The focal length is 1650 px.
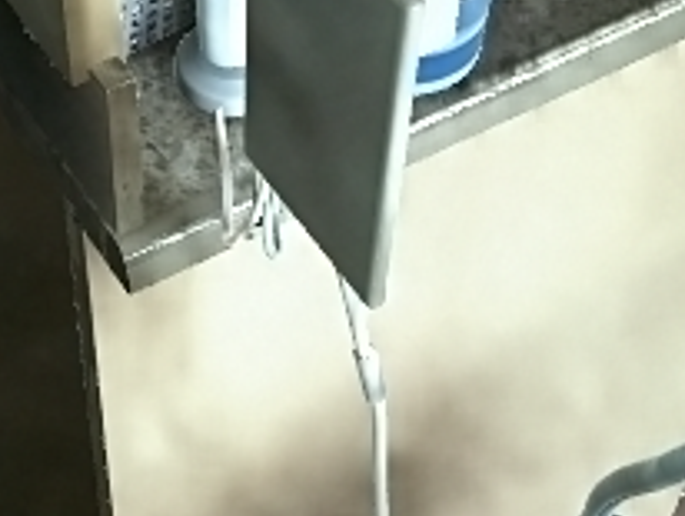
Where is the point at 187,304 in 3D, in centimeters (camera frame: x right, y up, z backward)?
(-7.3, -2.2, -77.2)

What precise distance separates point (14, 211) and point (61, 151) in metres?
0.913

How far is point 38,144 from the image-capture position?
0.691 meters

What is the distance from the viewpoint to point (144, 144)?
68.1 cm

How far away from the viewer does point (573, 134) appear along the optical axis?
0.867 metres

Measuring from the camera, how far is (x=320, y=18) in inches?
16.10

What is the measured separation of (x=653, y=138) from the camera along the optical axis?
920 millimetres

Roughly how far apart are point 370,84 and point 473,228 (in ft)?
1.579

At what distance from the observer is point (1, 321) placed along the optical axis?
1.477 m

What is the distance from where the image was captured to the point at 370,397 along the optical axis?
2.100ft

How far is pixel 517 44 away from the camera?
728 mm

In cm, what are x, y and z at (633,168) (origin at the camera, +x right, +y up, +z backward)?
(15.9, 4.9, -93.2)

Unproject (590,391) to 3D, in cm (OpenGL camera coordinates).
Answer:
(16.6, -9.0, -113.2)

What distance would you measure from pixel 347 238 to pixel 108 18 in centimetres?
17.2

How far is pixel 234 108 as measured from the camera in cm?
68.7
